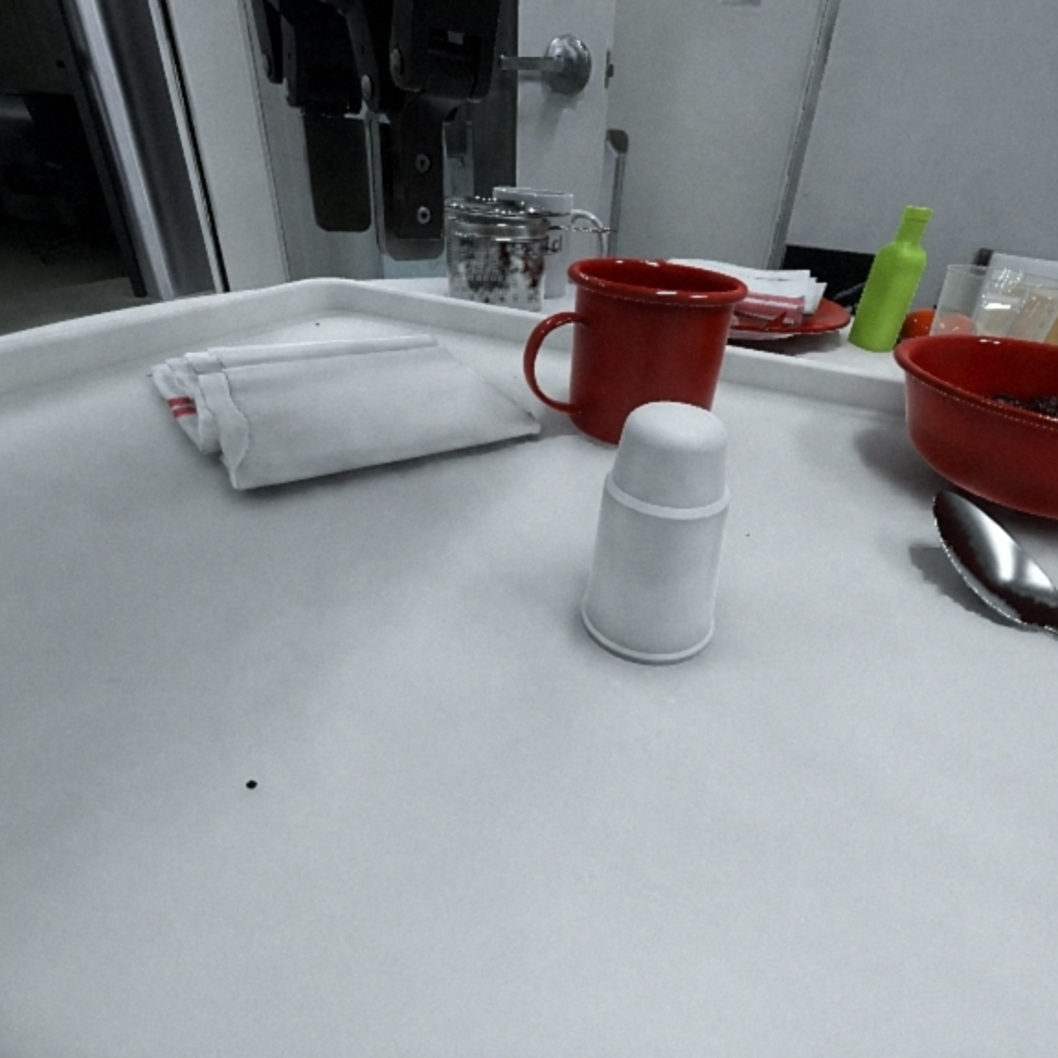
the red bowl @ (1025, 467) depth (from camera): 26.3 cm
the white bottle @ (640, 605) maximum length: 7.8 cm
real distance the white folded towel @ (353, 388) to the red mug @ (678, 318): 18.1 cm
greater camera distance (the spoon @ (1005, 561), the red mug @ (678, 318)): the red mug
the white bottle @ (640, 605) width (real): 3.7 cm
